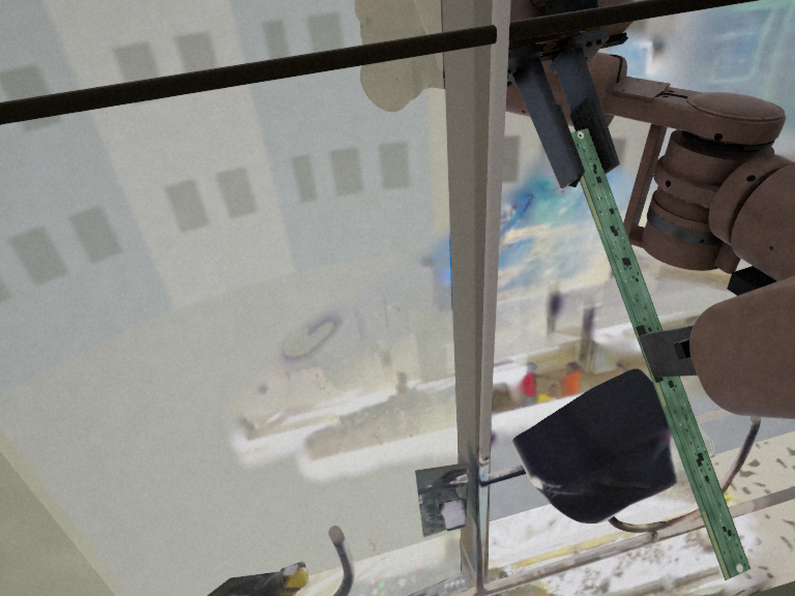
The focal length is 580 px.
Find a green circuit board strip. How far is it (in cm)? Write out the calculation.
Position in the image: (670, 394)
Endpoints: (576, 131), (737, 575)
Span in the image = √((737 - 576)² + (575 - 131)²) = 472 px
Real span ≈ 30.5 cm
Depth = focal length · real span / span in the image = 580 · 30.5 / 472 = 37.5 cm
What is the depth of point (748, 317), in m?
0.214
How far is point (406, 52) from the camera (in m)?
0.265
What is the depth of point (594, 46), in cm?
40.1
